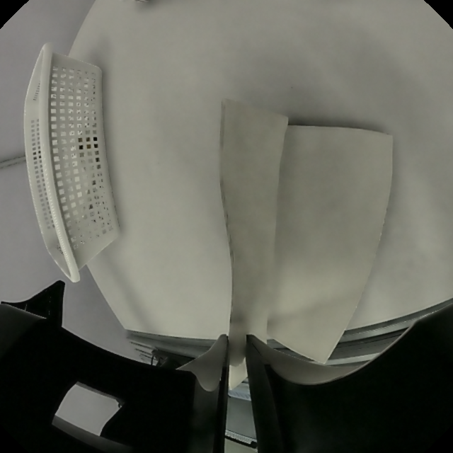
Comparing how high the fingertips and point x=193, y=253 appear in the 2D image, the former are lower.
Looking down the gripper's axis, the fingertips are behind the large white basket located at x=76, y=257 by 112 millimeters.
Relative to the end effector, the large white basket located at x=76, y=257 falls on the left.
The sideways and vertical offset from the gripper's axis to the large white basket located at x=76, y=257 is 203 millimeters left and 29 millimeters down.
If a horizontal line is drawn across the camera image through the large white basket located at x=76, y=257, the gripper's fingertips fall below it.
